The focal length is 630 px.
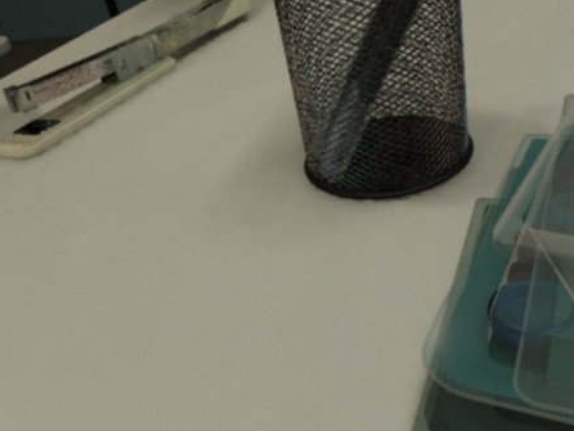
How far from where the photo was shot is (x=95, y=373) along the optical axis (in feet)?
0.74

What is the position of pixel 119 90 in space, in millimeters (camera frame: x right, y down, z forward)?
(-125, -93, 474)

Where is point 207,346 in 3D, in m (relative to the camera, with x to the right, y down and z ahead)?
(-0.028, 0.047, 0.226)

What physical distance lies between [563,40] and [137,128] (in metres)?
0.29

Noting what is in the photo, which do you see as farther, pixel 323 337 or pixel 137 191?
pixel 137 191

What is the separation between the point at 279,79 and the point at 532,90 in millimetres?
177

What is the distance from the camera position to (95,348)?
239mm

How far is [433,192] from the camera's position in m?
0.28

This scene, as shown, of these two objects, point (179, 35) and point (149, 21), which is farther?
point (149, 21)

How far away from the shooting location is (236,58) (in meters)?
0.51

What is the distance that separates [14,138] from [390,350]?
323mm

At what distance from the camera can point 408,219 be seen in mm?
267

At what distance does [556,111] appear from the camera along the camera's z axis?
0.32 m

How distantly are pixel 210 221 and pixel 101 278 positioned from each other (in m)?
0.06

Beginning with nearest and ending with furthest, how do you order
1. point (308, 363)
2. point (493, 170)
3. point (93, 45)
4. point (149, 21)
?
point (308, 363) < point (493, 170) < point (93, 45) < point (149, 21)

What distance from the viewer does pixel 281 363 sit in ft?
0.69

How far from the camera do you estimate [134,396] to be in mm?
213

